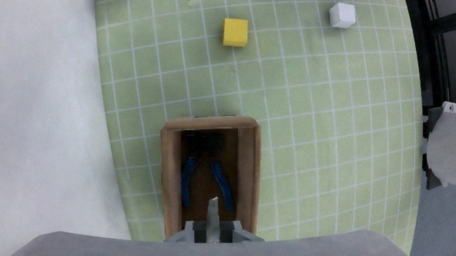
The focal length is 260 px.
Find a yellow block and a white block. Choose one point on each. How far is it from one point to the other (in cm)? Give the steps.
Yellow block: pixel (235, 31), depth ≈ 35.2 cm
White block: pixel (348, 18), depth ≈ 35.1 cm
Offset across the image ≈ 19.2 cm
Depth offset = 35.2 - 35.1 = 0.1 cm
Straight-line distance = √(offset across the image² + depth offset²) = √(19.2² + 0.1²) = 19.2 cm
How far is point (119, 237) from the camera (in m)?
0.370
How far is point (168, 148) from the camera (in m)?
0.278
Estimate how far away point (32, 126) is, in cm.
20.6
